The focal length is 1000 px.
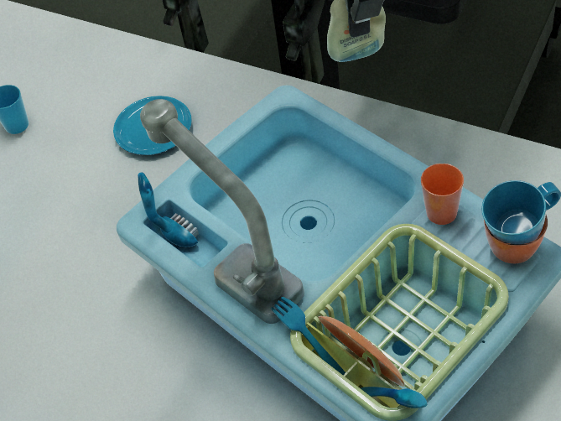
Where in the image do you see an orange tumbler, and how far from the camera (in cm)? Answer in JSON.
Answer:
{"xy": [445, 191], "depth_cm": 100.1}

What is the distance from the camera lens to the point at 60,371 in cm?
106.1

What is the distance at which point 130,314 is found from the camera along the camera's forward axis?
109.5cm

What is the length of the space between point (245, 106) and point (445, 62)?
76.0 cm

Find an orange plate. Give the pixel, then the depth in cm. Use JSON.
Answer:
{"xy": [345, 337], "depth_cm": 95.3}

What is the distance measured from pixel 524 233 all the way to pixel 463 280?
90 millimetres

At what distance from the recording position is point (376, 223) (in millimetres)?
1081

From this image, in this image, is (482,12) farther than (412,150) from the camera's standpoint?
Yes

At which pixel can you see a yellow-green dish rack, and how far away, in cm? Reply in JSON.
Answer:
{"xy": [364, 373], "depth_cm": 91.8}

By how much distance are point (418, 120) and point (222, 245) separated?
0.33m

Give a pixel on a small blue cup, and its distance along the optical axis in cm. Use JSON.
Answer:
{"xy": [7, 110], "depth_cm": 123.8}

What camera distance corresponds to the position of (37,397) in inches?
41.18

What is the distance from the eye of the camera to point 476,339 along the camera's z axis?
909mm

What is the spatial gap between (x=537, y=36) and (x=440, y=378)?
1.21 metres

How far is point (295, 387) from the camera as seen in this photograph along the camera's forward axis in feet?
3.35

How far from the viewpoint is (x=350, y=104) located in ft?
4.10

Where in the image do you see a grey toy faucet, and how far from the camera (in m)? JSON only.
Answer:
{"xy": [257, 273], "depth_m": 0.923}

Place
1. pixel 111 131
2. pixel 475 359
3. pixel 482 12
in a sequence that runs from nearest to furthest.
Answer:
pixel 475 359 < pixel 111 131 < pixel 482 12

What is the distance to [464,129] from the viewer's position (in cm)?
120.3

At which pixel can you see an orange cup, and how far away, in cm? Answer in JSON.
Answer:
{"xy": [518, 254], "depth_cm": 93.4}

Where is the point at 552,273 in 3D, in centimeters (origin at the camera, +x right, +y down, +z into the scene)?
(25.8, 6.0, 95.1)

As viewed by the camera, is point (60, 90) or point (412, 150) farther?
point (60, 90)

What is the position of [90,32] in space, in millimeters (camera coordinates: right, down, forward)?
(-263, -246, 1385)
